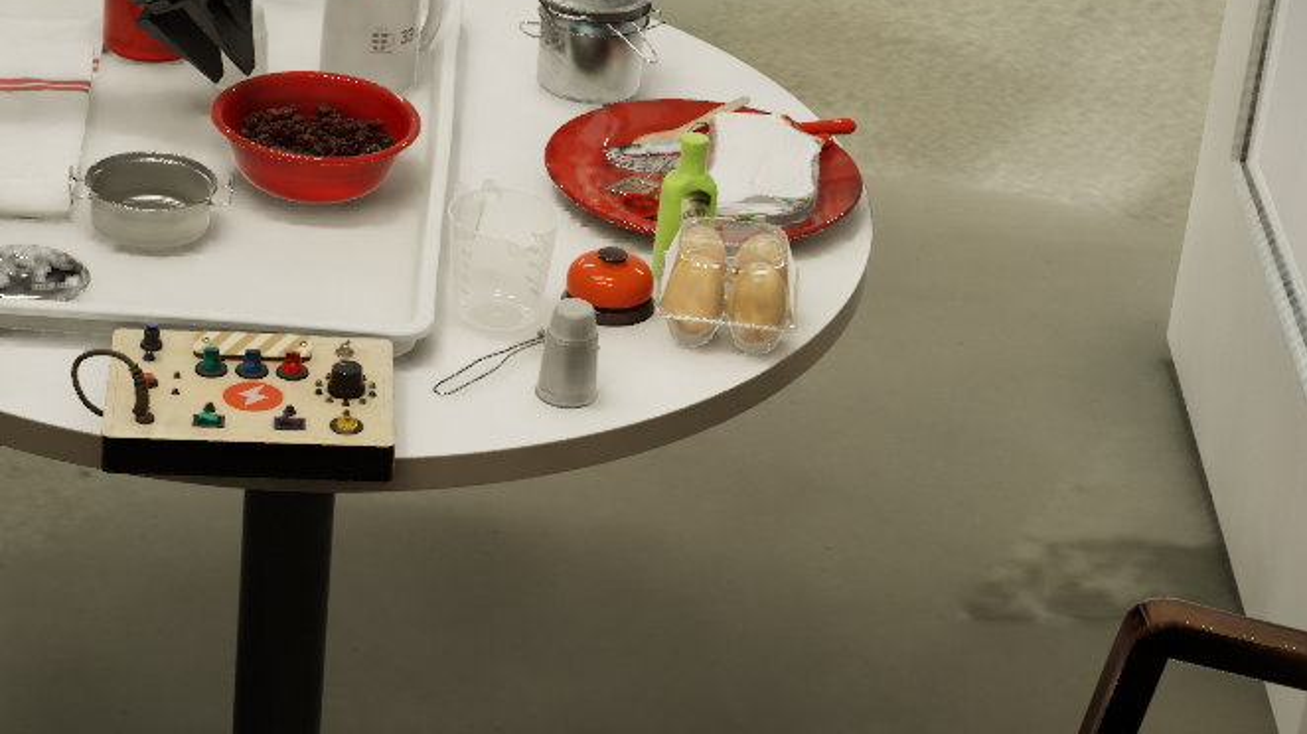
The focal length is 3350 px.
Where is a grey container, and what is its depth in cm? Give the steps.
Position in the image: (575, 324)
Edges: (566, 298), (566, 408)
Size in the image = 408 - 298 = 110 px
Physical size ~ 7.8 cm
Depth = focal length * physical size / size in the image = 3350 * 7.8 / 110 = 237.5 cm
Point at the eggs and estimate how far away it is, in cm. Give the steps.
Position in the image: (753, 300)
Edges: (657, 277), (799, 291)
Size in the image = sqrt((799 - 657)**2 + (291 - 277)**2) = 143 px
Physical size ~ 10.6 cm
Depth = focal length * physical size / size in the image = 3350 * 10.6 / 143 = 248.3 cm
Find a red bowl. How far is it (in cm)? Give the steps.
Position in the image: (391, 109)
Edges: (225, 137), (418, 137)
Size in the image = 418 - 225 = 193 px
Physical size ~ 14.9 cm
Depth = focal length * physical size / size in the image = 3350 * 14.9 / 193 = 258.6 cm
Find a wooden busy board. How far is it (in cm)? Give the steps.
Position in the image: (212, 377)
Edges: (104, 396), (394, 406)
Size in the image = sqrt((394 - 104)**2 + (406 - 396)**2) = 290 px
Physical size ~ 19.5 cm
Depth = focal length * physical size / size in the image = 3350 * 19.5 / 290 = 225.3 cm
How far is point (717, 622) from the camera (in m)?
3.47
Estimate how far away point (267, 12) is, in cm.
291.3
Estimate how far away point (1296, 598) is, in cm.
335.0
